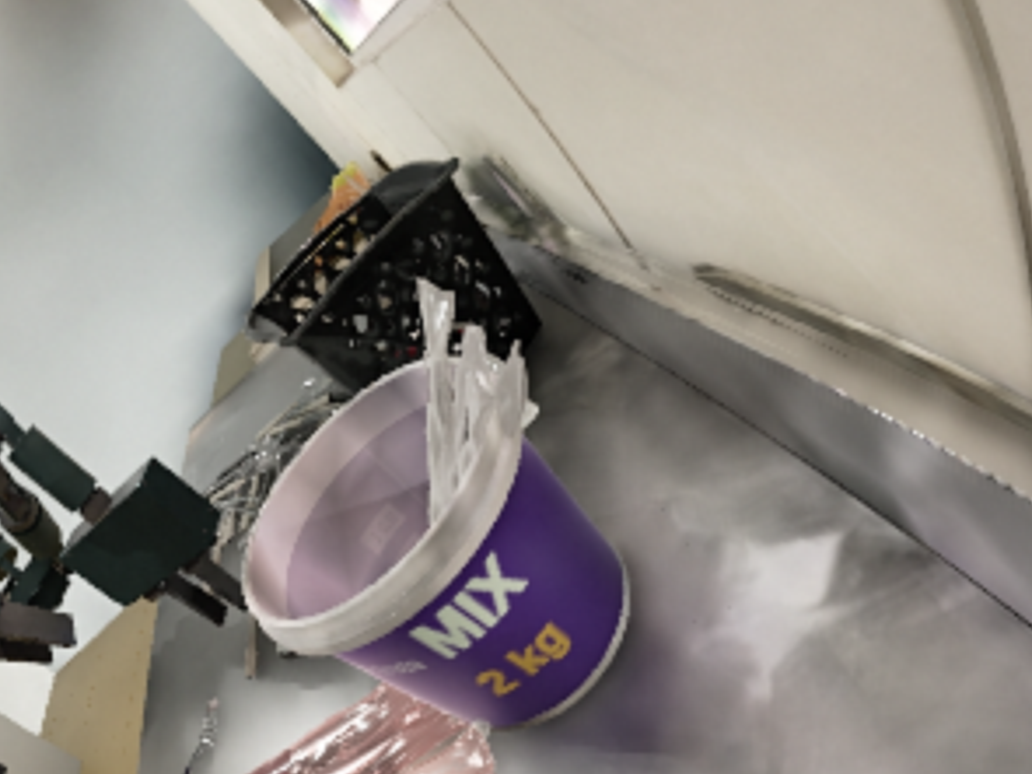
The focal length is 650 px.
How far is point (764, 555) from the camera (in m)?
0.328
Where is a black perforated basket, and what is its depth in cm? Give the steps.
Pixel: (407, 250)
Opposite edges: (294, 347), (492, 243)
Apparent size = sqrt((492 - 294)^2 + (347 - 243)^2) = 224 px
True size: about 21.4 cm
Distance = focal length * true size / apparent size = 650 * 21.4 / 224 = 62.1 cm
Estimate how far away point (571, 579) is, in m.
0.325
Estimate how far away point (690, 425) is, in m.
0.439
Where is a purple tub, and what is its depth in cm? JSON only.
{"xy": [543, 614], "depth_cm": 31.1}
